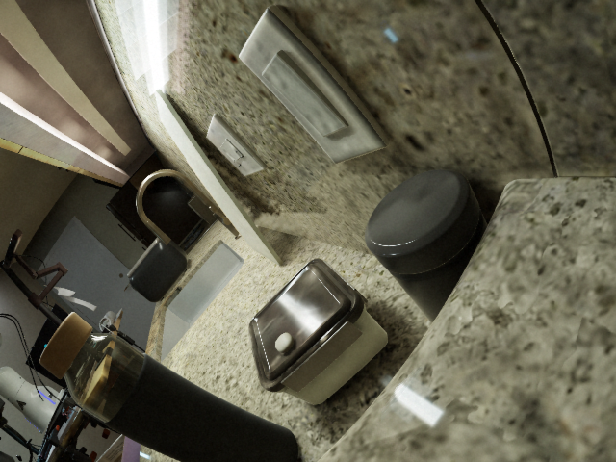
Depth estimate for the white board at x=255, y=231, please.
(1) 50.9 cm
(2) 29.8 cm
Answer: 1
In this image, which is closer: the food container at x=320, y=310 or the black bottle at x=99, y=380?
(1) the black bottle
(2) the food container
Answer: 1
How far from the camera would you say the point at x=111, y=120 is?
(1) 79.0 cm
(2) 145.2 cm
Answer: 1
